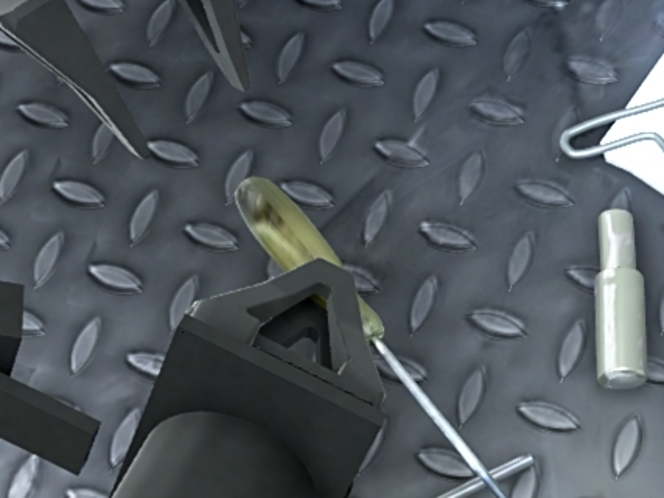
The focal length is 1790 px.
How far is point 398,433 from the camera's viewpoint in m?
0.73

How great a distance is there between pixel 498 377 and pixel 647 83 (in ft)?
0.51

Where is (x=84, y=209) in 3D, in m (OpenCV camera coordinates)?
(-0.111, -0.018, 0.810)

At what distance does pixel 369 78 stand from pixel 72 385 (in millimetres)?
195

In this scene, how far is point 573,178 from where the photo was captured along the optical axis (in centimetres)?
78.4

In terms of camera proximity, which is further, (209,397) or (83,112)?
(83,112)

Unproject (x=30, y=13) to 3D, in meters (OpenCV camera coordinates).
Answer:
(-0.093, -0.073, 0.559)

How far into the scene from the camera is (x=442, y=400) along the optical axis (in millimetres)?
740

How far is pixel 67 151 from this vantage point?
826mm

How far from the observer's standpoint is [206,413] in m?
0.53

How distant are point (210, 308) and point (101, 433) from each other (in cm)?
23.5

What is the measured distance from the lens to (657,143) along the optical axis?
2.554ft

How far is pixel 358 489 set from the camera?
725 mm

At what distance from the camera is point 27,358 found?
777 mm

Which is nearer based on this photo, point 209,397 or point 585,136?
point 209,397

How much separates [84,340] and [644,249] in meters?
0.24
